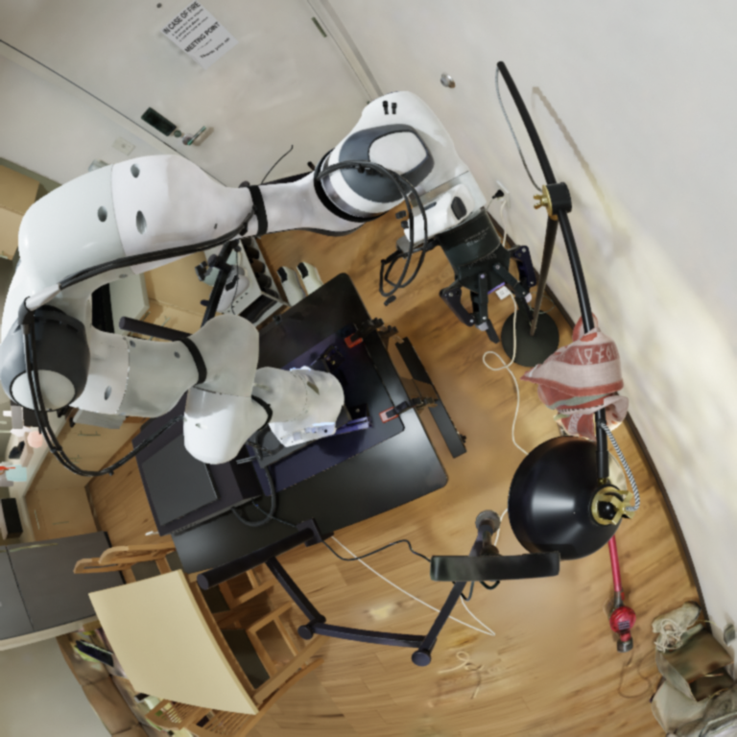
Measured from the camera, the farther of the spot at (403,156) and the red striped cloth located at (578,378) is the red striped cloth located at (578,378).
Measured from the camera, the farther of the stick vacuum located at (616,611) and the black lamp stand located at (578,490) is the stick vacuum.
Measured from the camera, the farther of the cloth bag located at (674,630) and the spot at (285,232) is the spot at (285,232).
